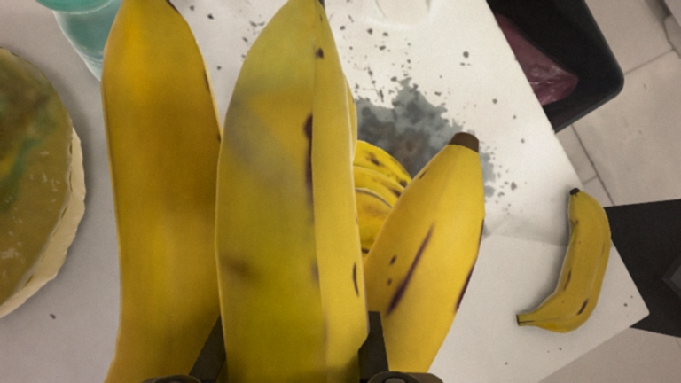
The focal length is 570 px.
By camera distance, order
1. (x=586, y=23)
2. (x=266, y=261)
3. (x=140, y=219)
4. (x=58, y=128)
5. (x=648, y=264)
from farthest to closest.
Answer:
(x=586, y=23) → (x=648, y=264) → (x=58, y=128) → (x=140, y=219) → (x=266, y=261)

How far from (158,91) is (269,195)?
58mm

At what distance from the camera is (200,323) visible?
0.161 m

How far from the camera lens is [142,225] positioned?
156 mm

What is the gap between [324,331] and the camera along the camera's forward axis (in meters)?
0.124

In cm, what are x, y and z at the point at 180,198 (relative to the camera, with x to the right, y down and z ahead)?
(-4.4, 0.2, 15.6)

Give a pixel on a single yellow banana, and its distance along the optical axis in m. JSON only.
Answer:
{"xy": [583, 299], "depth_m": 0.516}

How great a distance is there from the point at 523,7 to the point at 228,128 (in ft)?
3.500

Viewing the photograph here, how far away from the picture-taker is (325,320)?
0.124 meters

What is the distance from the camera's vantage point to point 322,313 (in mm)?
124

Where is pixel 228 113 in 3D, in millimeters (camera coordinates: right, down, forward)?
(-26, -18, 131)

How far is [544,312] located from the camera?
0.527 meters

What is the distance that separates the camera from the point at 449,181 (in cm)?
17.0

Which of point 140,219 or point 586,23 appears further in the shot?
point 586,23

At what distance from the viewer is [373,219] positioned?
15.38 inches

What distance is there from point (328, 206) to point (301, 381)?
0.039 meters

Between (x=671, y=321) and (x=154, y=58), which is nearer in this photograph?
(x=154, y=58)

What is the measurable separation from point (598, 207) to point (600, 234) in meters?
0.028
